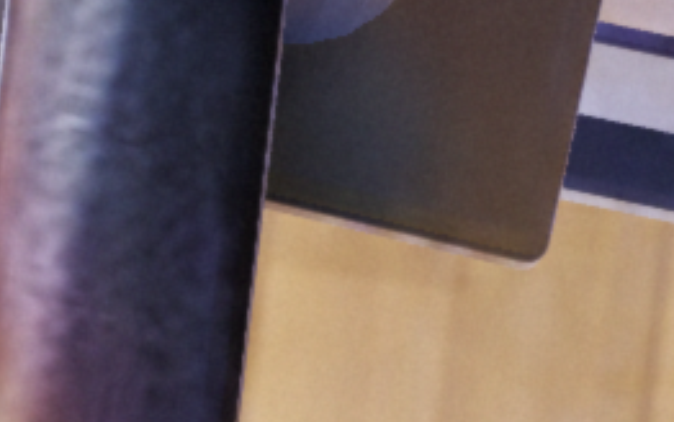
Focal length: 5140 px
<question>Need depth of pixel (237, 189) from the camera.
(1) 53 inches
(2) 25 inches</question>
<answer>2</answer>
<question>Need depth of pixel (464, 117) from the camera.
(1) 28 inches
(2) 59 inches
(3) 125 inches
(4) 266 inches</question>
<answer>1</answer>
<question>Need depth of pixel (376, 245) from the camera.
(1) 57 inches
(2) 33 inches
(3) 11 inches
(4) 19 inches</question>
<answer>1</answer>
